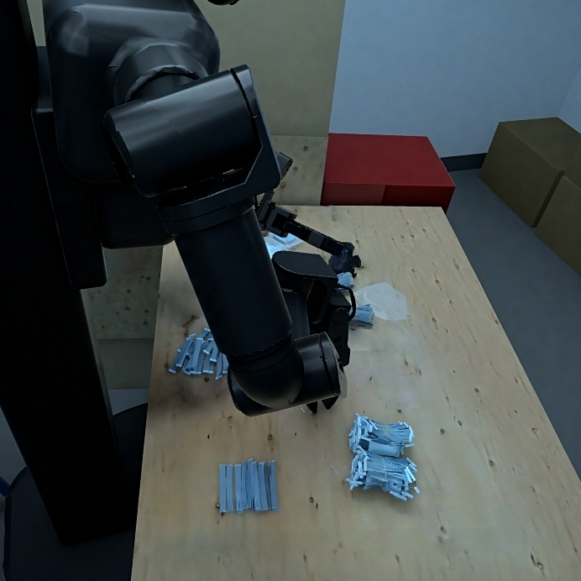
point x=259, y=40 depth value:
132.4 cm.
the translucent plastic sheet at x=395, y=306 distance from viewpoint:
131.4 cm.
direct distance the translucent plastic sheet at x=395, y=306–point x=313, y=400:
70.9 cm.
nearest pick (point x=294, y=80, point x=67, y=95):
Point x=67, y=95.
